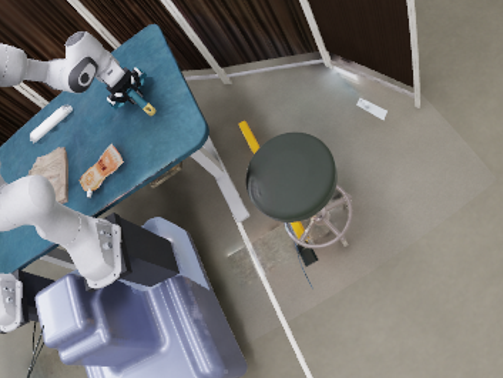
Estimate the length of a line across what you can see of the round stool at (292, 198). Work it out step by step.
Actual size ≈ 26.8 cm
Opposite edges: (262, 213), (337, 178)
Size in pixels = √((337 - 262)² + (213 - 178)²) = 83 px
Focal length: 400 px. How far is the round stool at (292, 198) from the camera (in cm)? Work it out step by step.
Depth = focal length × actual size / size in pixels = 400 × 26.8 / 83 = 129.2 cm
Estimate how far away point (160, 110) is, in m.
1.33
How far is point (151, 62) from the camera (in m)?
1.47
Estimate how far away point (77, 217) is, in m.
1.03
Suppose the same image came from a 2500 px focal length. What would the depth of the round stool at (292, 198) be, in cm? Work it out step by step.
Depth = focal length × actual size / size in pixels = 2500 × 26.8 / 83 = 807.2 cm
